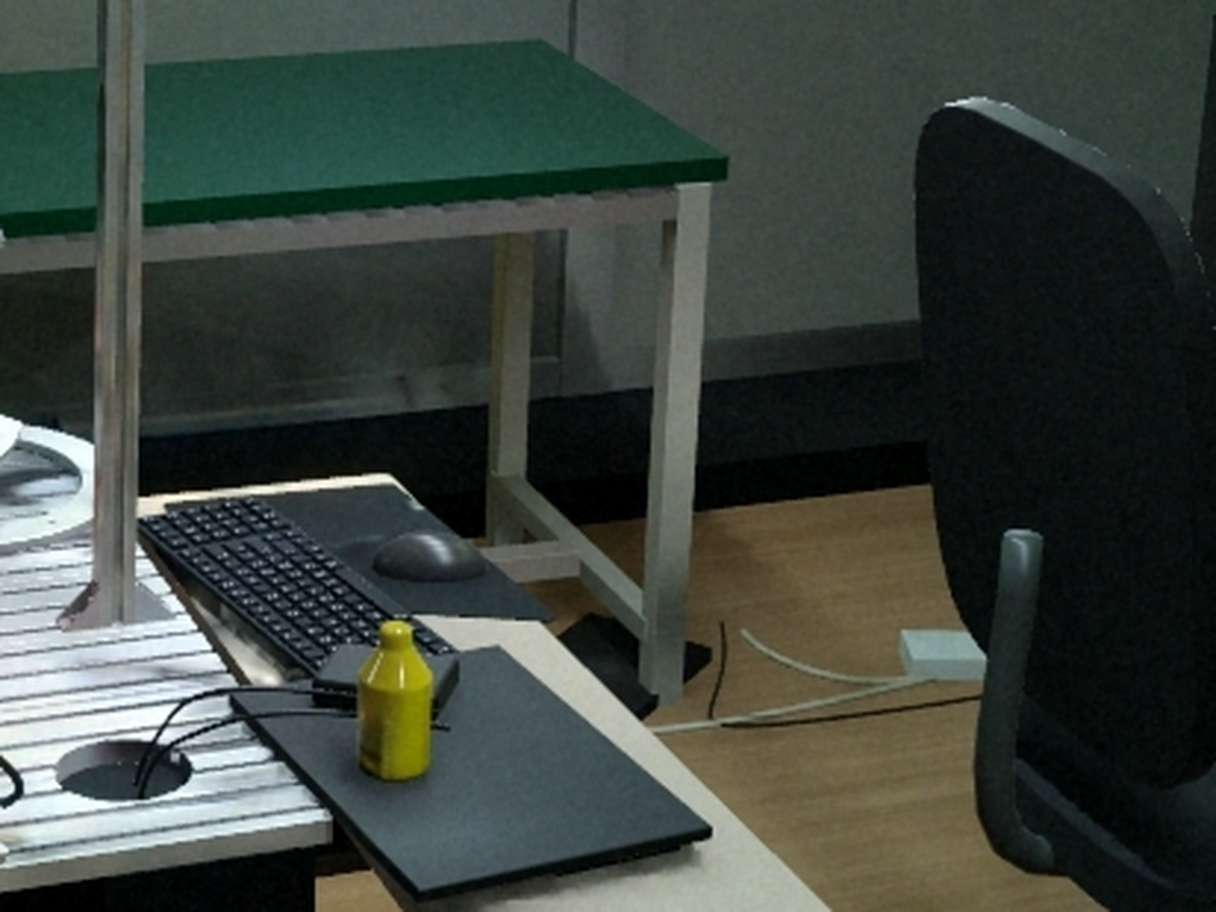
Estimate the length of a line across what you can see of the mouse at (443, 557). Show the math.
Physical size ≈ 9.5 cm
Edge pixels: (373, 557), (485, 557)
Size in the image = 485 − 373 = 112 px
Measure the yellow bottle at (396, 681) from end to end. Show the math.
Physical size ≈ 11.9 cm
Edge pixels: (396, 621), (396, 781)
Size in the image = 781 − 621 = 160 px
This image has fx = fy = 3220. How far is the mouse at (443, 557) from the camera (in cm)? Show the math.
Distance = focal length × physical size / size in the image = 3220 × 9.5 / 112 = 273.1 cm
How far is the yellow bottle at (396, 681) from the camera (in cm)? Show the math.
Distance = focal length × physical size / size in the image = 3220 × 11.9 / 160 = 239.5 cm
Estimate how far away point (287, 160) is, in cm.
390.4
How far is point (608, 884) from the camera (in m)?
2.271
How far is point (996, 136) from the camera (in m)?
2.738
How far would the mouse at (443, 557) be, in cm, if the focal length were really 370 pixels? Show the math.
Distance = focal length × physical size / size in the image = 370 × 9.5 / 112 = 31.4 cm
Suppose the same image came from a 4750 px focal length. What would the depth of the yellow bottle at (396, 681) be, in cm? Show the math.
Distance = focal length × physical size / size in the image = 4750 × 11.9 / 160 = 353.3 cm
